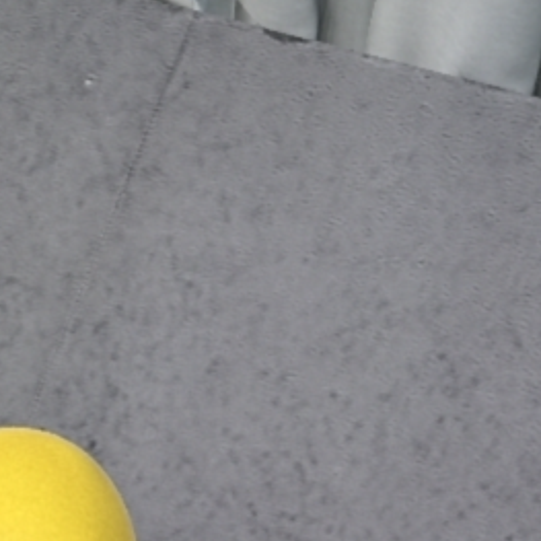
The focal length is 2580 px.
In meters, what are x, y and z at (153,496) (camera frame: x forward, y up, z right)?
(0.728, -0.064, -0.033)

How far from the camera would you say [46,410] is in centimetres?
74.6

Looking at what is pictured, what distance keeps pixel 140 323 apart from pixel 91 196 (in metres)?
0.06

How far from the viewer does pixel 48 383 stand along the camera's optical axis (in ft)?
2.47

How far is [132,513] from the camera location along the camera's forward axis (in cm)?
72.2

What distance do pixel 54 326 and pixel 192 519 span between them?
0.273 ft

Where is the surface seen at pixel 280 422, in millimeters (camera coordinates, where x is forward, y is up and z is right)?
(754, -45, 3)

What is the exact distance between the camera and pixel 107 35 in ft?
2.86

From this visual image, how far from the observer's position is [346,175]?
0.84m

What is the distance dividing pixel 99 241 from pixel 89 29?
10.2 cm

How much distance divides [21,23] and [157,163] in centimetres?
7.9

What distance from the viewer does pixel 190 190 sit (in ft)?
2.69

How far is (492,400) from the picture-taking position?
30.36 inches

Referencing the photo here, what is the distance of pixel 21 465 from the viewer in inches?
24.55

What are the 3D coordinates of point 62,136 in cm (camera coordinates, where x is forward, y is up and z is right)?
(83.2, 4.3, -6.6)

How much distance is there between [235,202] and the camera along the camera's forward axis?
82.0 centimetres
